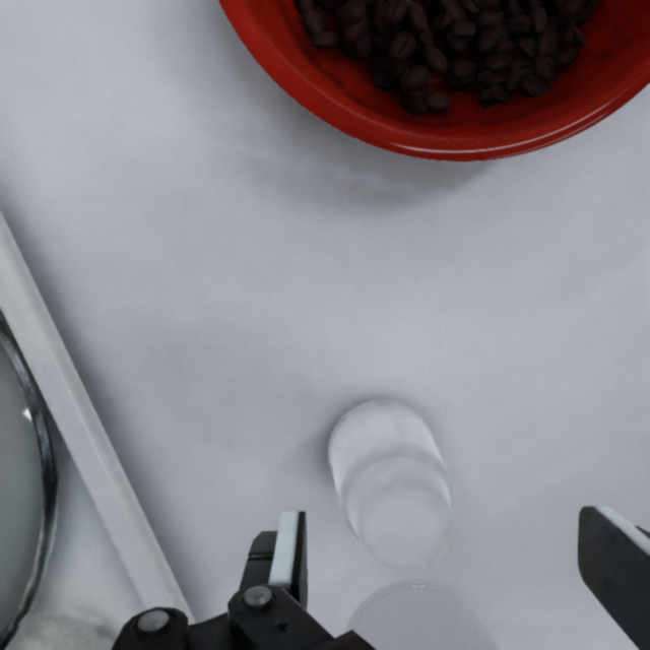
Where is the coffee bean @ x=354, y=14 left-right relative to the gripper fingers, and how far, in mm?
About 21 millimeters to the left, I think.

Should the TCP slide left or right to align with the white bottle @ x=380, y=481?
It's left for the white bottle @ x=380, y=481.

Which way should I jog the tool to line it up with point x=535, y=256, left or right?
Right, judging by the image.

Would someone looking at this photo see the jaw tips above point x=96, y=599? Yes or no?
Yes.

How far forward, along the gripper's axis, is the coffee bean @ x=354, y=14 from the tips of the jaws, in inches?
About 2 inches, forward only.

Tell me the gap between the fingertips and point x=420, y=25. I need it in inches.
The gap is 7 inches.

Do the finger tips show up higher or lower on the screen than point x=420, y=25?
In the frame, the finger tips appear lower than point x=420, y=25.

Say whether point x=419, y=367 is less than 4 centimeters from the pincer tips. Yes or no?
no

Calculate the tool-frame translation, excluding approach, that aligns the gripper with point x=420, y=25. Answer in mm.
You'd move 2 millimeters to the right and 160 millimeters up.

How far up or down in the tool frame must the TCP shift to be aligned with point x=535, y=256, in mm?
It's 79 millimeters up.

